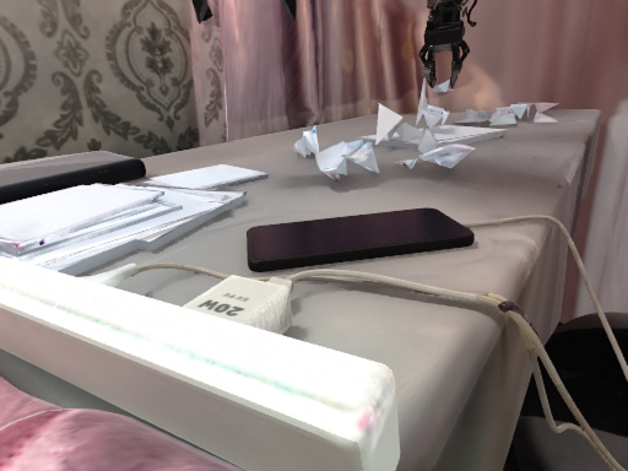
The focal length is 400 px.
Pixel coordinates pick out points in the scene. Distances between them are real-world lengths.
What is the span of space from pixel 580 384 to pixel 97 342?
94.8 centimetres

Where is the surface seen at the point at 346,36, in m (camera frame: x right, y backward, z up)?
(0.100, -1.243, 0.613)

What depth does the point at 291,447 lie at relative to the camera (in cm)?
9.6

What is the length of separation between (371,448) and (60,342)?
0.365 ft

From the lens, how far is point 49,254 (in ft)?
0.887

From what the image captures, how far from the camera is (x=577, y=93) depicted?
1132 millimetres

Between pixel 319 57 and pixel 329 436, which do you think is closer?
pixel 329 436

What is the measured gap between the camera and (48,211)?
0.331m

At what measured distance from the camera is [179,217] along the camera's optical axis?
0.332 meters

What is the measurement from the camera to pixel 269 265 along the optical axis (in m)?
0.248

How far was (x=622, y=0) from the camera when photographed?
1017 mm

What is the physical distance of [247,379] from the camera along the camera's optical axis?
101 mm

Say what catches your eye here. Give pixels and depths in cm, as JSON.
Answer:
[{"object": "white power strip", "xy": [252, 413], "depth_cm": 9.7}, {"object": "white cable", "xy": [535, 341], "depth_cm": 19.3}, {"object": "black phone", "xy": [400, 241], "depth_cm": 26.3}]

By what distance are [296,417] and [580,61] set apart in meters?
1.353

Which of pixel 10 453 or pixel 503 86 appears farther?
pixel 503 86

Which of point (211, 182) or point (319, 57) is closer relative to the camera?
point (211, 182)

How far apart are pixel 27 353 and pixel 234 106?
851mm

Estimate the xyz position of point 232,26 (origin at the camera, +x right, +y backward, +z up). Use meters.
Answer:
(-0.176, -0.873, 0.452)
